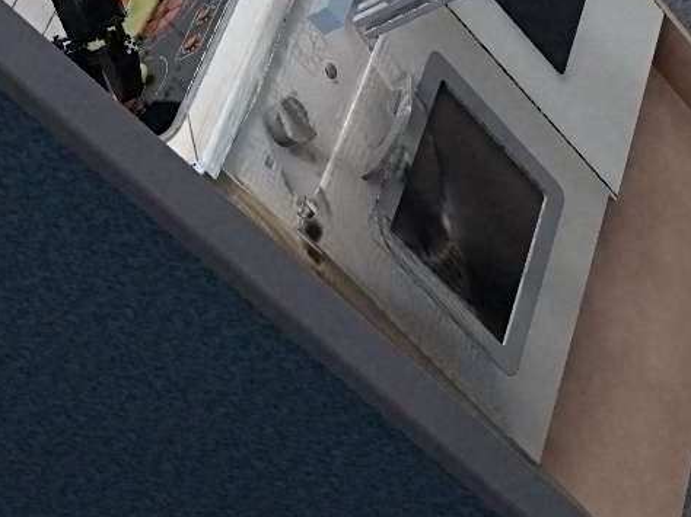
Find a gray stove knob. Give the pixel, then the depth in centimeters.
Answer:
(290,120), 170.3 centimeters

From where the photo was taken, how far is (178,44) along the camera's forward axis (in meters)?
1.794

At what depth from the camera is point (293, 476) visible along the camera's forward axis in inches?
62.08

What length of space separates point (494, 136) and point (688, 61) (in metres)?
0.423

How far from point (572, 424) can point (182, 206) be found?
71.2 cm

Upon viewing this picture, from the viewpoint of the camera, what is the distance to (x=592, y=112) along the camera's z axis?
2073 mm

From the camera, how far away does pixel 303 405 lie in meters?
1.503

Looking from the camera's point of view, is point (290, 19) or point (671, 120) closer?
point (290, 19)

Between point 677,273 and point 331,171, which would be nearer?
point 331,171

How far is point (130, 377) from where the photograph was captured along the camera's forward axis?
1.523 metres

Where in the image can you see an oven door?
[477, 265]

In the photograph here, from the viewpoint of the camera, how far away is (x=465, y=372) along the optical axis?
179.8cm

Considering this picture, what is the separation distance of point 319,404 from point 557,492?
20.5 centimetres

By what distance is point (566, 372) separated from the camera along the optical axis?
200.7 cm

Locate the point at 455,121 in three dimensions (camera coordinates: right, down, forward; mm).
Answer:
(96, -119, 1897)

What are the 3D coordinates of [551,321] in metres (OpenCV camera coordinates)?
(0.181, 0.055, 1.913)

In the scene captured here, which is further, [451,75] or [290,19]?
[451,75]

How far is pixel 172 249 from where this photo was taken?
139.8cm

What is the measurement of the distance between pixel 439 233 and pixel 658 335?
0.398 meters
